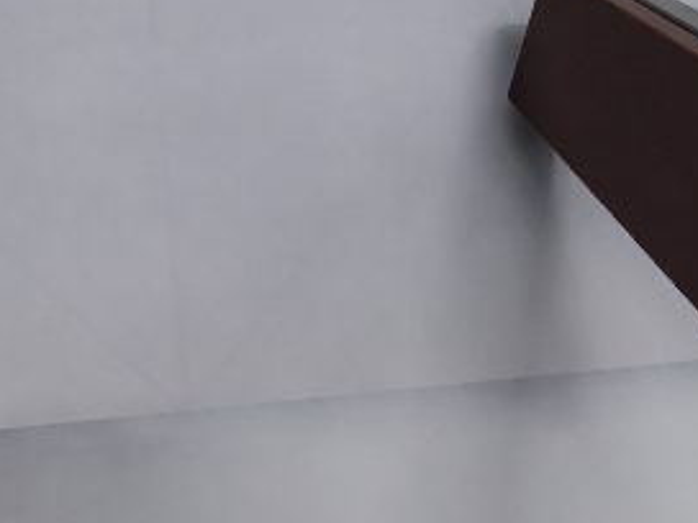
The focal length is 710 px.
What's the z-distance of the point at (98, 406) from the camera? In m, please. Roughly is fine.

0.08 metres or so.

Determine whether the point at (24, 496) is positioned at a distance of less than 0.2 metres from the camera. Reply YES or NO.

YES

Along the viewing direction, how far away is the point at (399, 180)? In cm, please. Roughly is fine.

Estimated at 10 centimetres.

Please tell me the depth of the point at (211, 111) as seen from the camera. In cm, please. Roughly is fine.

Roughly 10 centimetres from the viewpoint.

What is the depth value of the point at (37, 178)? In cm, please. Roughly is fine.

About 9 centimetres from the camera.

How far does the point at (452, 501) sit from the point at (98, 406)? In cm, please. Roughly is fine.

Straight line: 4 centimetres.

